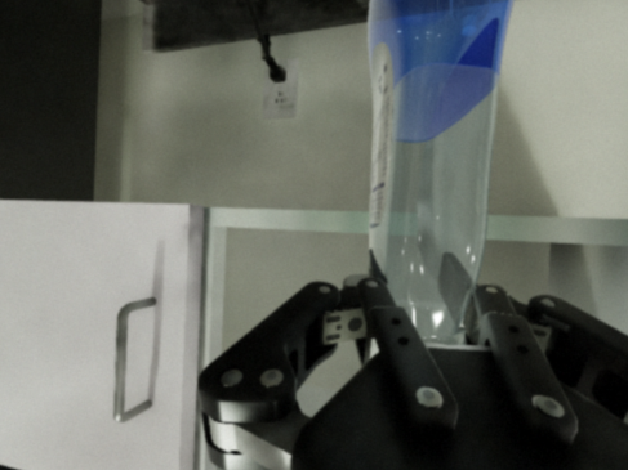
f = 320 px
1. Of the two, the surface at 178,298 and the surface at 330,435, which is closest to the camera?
surface at 330,435
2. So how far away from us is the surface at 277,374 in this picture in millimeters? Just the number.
80
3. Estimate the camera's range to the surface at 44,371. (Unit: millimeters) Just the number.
377
